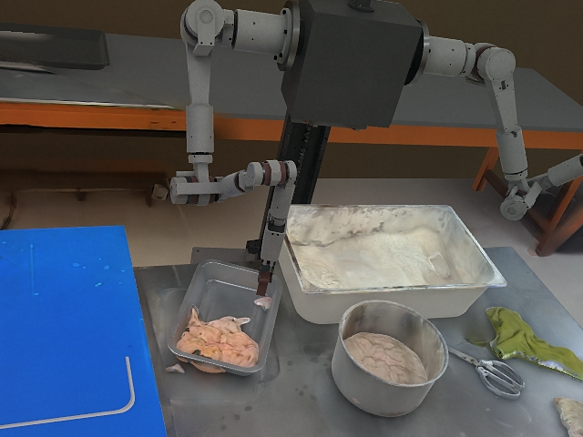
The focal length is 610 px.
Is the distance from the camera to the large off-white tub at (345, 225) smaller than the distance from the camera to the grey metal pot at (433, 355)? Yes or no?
no
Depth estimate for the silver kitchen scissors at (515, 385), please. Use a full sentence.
In this image, the depth of the silver kitchen scissors at (515, 385) is roughly 1.43 meters.
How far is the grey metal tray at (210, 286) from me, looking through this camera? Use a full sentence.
The camera is separated from the grey metal tray at (210, 286) by 1.50 meters.
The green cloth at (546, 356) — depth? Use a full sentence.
The camera depth at the green cloth at (546, 356) is 1.49 meters.
